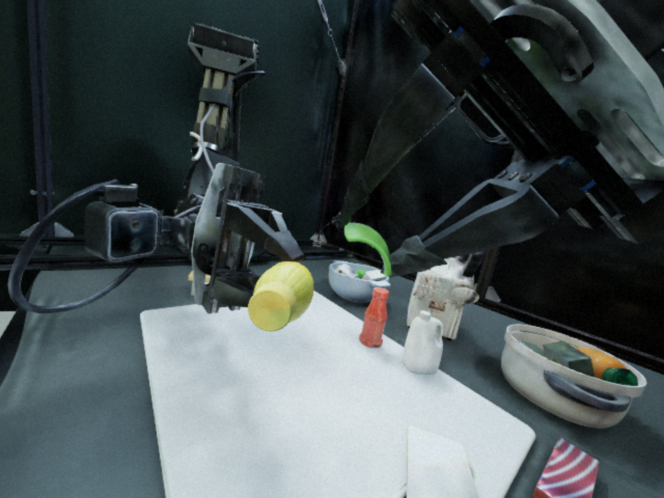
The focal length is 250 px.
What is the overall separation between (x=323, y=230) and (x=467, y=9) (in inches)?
36.30

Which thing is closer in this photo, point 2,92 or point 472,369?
point 472,369

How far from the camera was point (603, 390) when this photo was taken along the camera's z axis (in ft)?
0.81

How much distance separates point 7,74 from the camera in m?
0.45

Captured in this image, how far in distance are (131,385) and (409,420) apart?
24.3cm

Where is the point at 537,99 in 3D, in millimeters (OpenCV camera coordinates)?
(80, -58, 102)

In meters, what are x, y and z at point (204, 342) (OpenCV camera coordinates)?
(-0.142, 0.105, 0.278)

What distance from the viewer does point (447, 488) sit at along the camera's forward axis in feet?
0.56

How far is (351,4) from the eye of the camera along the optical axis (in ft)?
2.89

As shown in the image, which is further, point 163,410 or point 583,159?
point 163,410

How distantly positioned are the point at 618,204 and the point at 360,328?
1.015ft

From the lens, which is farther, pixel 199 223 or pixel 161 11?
pixel 161 11

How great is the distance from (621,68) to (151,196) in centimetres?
78.8

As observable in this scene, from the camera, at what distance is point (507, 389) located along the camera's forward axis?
1.002 feet

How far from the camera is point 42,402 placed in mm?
185

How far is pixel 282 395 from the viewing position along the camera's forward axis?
0.23m

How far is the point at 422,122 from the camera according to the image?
10.3 cm
